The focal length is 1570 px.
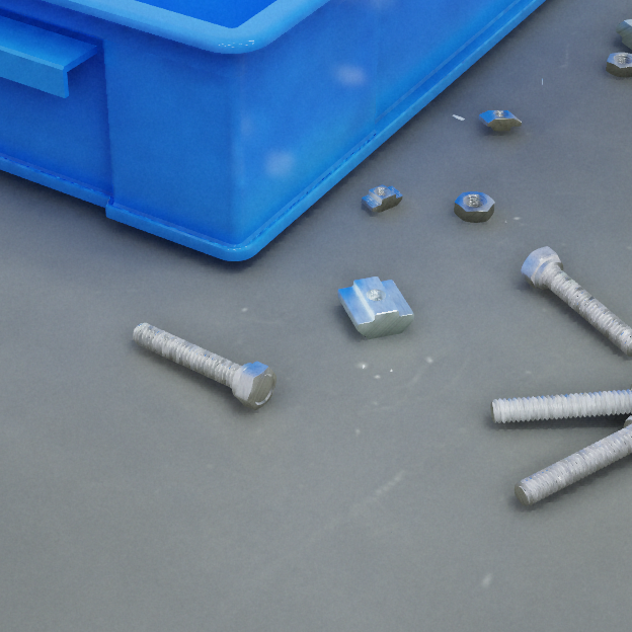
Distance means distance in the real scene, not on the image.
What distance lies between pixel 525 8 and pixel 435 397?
0.253m

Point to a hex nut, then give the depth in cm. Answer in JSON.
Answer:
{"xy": [480, 216], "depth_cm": 54.1}

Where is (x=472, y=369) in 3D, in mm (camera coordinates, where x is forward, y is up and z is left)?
(478, -16, -48)

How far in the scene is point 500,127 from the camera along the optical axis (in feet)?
1.936

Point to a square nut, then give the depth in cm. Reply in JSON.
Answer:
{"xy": [370, 311], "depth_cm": 48.6}

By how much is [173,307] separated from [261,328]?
3.0 cm

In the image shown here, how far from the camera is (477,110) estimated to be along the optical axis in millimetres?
607

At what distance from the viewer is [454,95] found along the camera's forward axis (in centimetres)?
61.6

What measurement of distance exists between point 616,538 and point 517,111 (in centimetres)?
23.3

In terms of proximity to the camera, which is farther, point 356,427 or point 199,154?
point 199,154

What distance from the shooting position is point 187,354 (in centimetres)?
46.8

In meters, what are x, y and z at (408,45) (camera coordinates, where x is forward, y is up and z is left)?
(0.588, 0.102, -0.035)

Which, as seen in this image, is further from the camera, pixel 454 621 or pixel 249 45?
pixel 249 45

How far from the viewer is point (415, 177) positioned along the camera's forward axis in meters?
0.566

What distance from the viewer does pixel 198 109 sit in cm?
49.2

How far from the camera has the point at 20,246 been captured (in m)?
0.526

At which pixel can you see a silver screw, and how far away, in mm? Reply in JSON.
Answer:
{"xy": [546, 261], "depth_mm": 505}

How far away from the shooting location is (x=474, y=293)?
510 millimetres

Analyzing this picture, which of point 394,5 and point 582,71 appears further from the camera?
point 582,71
